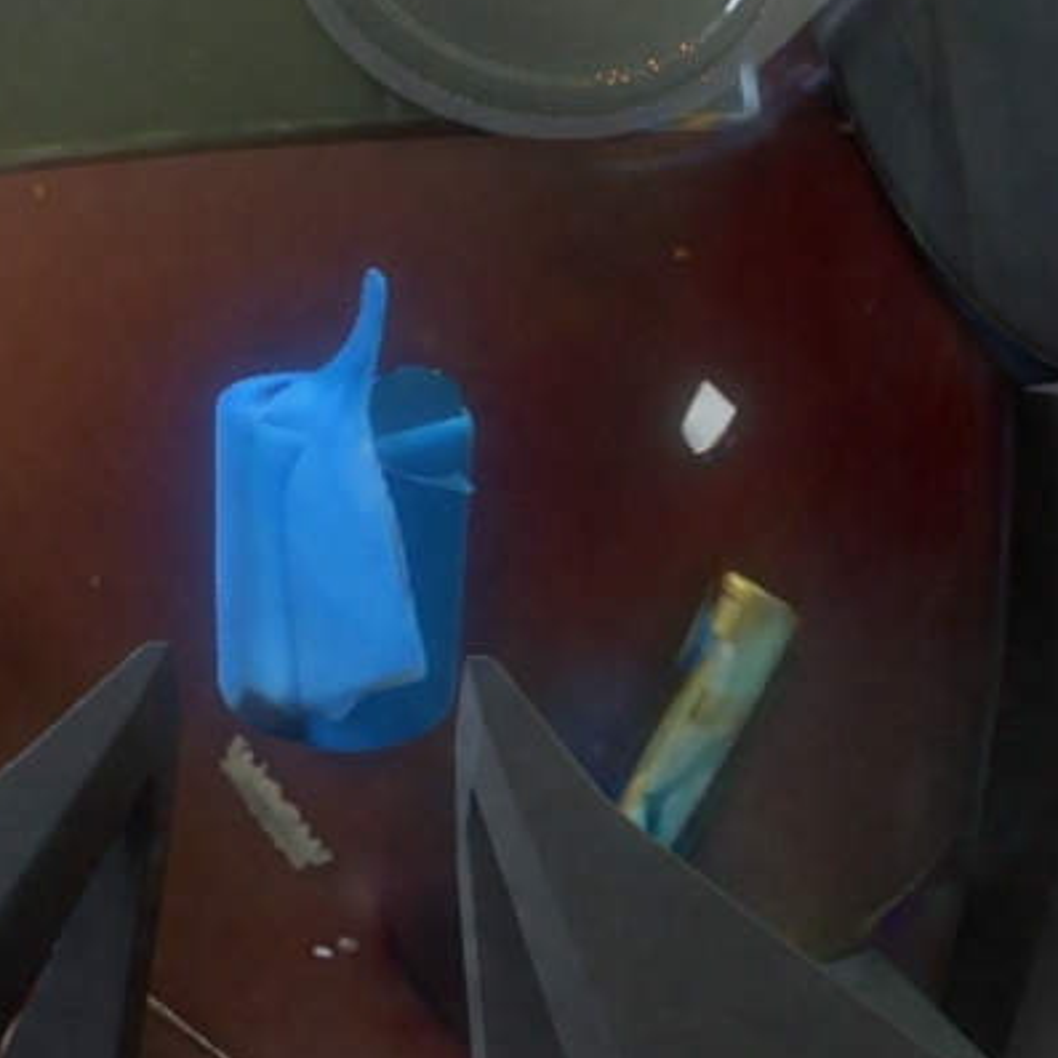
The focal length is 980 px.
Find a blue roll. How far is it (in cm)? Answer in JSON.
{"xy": [331, 624], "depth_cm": 16.0}
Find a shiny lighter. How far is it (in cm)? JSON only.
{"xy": [758, 635], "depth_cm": 22.5}
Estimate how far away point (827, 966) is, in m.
0.253
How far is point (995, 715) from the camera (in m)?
0.255
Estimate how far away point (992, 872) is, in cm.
24.8
